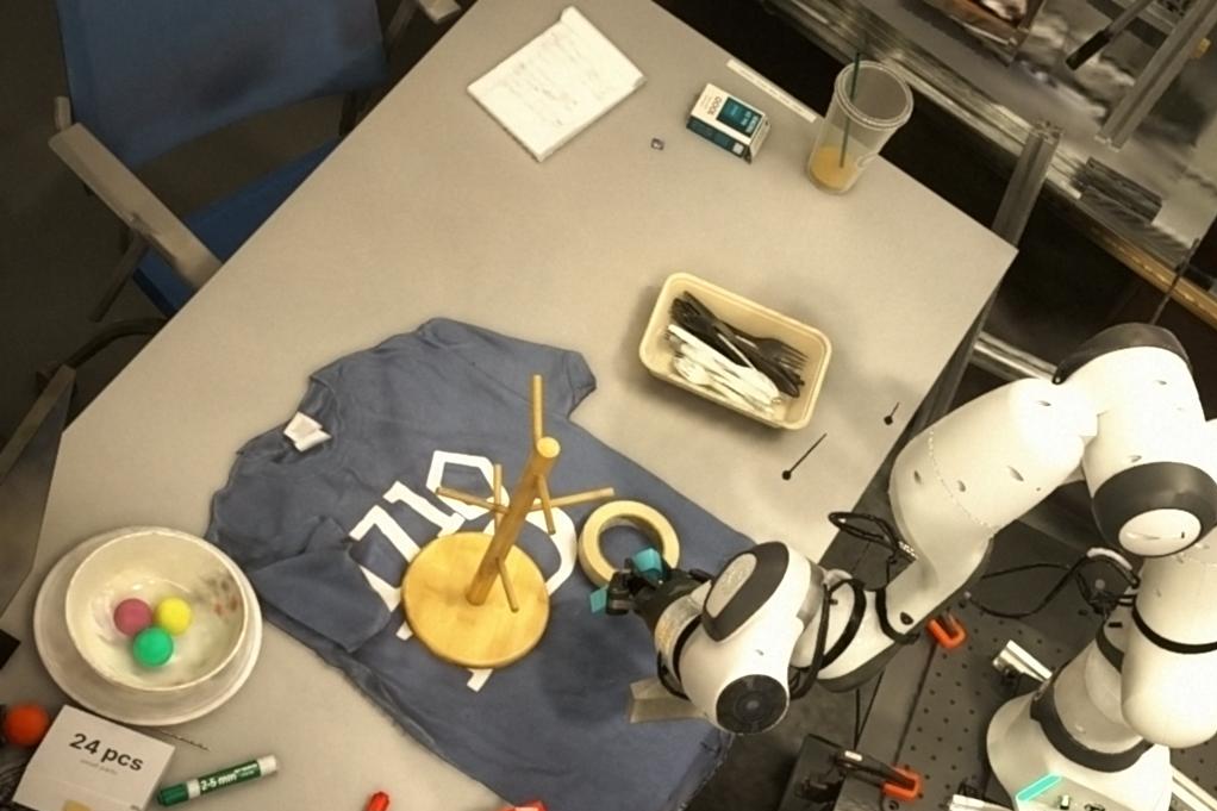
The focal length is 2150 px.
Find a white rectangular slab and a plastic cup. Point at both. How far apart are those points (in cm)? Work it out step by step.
White rectangular slab: at (578, 72), depth ≈ 276.7 cm
Plastic cup: at (844, 162), depth ≈ 275.6 cm
Gap across the image ≈ 36.2 cm
Depth gap = 276.7 - 275.6 = 1.1 cm
Total distance = √(gap across the image² + depth gap²) = √(36.2² + 1.1²) = 36.2 cm
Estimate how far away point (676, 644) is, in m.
2.09
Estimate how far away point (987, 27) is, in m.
2.97
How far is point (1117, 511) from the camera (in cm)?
180.4
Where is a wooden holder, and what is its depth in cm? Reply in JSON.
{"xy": [469, 619], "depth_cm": 235.2}
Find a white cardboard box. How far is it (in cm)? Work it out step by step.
Position in the image: (87, 783)
Edges: (35, 751), (152, 796)
Apparent size = √((152 - 35)² + (796 - 751)²) = 125 px
Actual size ≈ 12.0 cm
Depth = focal length · actual size / apparent size = 2150 · 12.0 / 125 = 206.4 cm
